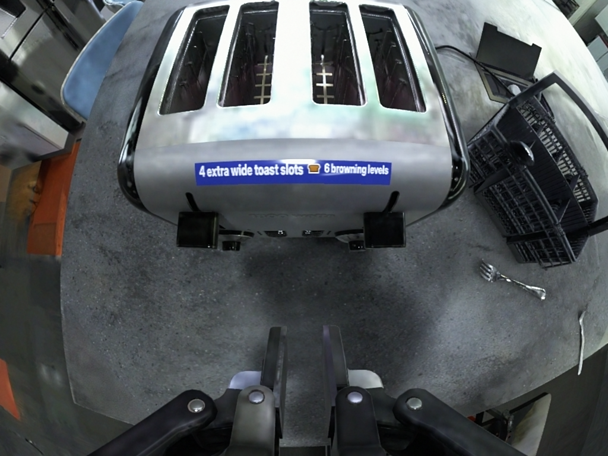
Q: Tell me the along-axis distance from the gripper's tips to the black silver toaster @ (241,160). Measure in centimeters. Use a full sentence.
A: In the pointing direction, the distance still to close between the jaws and the black silver toaster @ (241,160) is 6.7 cm.
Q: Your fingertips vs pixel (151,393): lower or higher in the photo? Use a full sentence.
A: In the photo, the fingertips appear higher than pixel (151,393).
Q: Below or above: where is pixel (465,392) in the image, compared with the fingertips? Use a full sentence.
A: In the image, pixel (465,392) is below the fingertips.
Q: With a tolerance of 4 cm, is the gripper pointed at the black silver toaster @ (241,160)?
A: No.
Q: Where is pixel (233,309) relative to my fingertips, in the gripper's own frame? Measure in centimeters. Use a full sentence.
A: Move the gripper 9.0 cm to the left, 10.3 cm down and 18.1 cm forward.
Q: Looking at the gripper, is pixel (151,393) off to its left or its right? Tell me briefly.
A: Pixel (151,393) lies to the gripper's left.
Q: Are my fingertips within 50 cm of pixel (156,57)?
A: Yes.
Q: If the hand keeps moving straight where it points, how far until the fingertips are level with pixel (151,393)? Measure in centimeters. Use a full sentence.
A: The along-axis distance from the fingertips to pixel (151,393) works out to 11.7 cm.
